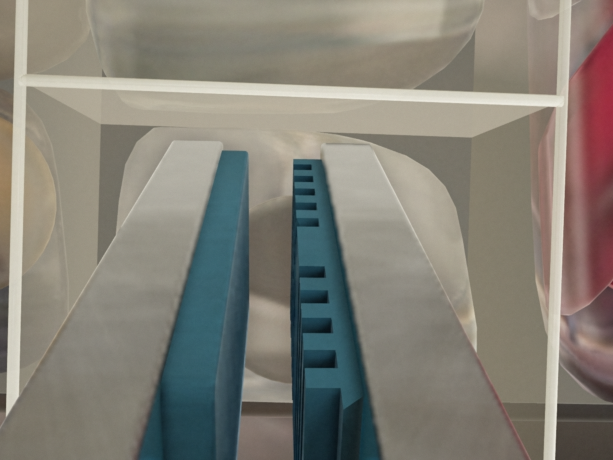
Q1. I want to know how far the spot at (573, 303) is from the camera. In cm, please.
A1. 8.0 centimeters, roughly.

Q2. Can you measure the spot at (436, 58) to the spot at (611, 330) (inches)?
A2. They're about 1.6 inches apart.

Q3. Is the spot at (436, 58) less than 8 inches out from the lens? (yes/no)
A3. yes

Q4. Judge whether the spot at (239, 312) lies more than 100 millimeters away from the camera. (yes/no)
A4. no

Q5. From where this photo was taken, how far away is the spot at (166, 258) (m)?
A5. That's 0.053 meters.

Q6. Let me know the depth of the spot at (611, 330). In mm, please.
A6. 88 millimeters.

